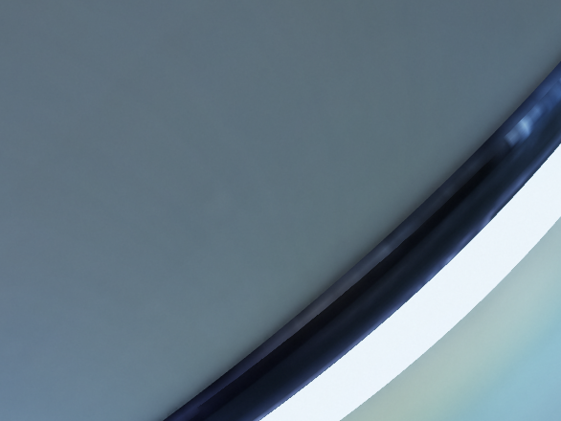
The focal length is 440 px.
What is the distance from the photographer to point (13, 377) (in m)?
0.057

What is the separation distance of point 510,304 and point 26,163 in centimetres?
11.4

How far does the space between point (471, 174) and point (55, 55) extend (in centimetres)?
7.2

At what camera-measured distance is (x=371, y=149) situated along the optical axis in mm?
68

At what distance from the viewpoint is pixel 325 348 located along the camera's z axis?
0.083 meters

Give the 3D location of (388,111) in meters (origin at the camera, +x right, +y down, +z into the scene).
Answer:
(0.017, -0.015, 0.065)

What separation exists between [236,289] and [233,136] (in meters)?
0.026

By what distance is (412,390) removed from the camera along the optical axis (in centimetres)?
10.5

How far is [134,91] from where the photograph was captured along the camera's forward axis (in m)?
0.046

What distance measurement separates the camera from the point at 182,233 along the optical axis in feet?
0.193

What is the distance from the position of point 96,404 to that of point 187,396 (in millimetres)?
18

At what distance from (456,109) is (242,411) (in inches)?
2.78

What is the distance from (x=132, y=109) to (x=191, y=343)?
42mm

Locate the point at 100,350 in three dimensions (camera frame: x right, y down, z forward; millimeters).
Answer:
(-28, 22, 62)

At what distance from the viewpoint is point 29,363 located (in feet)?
0.186

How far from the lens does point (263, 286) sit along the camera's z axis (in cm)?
7.2

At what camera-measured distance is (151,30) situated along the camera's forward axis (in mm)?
44

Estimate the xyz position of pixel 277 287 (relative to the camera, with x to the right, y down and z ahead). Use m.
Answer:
(0.000, 0.013, 0.074)
